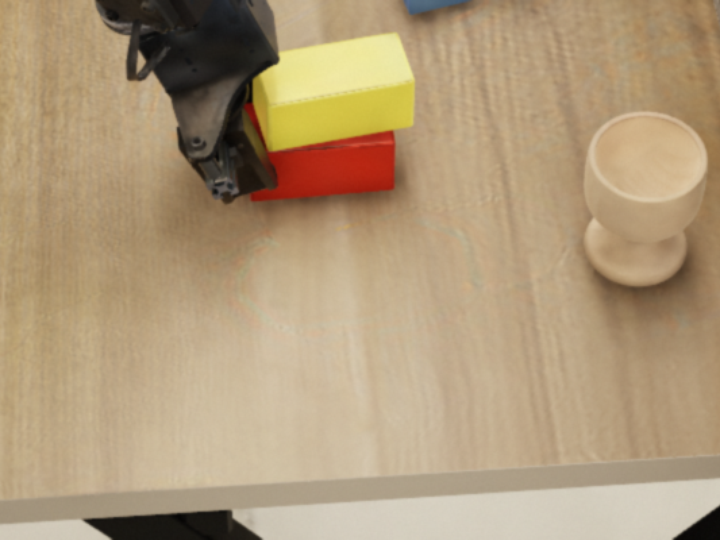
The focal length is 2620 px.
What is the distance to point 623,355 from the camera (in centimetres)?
104.5

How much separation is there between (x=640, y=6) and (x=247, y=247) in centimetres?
22.0

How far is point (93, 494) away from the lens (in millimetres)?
1002

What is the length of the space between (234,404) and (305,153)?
11.2 centimetres

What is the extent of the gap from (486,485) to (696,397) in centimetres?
9.1

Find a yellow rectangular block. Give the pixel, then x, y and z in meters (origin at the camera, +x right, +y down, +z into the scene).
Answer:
(357,87), at (-0.001, -0.073, 1.051)

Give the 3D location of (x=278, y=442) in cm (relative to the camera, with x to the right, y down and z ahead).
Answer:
(-3.1, 6.7, 101.8)

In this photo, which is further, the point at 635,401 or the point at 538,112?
the point at 538,112

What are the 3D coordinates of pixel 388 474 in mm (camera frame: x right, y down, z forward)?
(11, 79, 1009)

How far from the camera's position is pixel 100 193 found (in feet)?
3.59

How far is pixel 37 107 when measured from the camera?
3.683 feet

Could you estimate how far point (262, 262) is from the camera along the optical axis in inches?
42.20

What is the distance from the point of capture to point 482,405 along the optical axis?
1029mm

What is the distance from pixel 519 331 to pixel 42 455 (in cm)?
19.6

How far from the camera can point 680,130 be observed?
104.5 cm

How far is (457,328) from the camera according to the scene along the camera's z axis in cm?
105.2

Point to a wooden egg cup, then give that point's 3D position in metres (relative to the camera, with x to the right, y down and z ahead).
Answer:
(634,228), at (0.108, -0.016, 1.032)

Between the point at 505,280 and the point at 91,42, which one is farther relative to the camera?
the point at 91,42
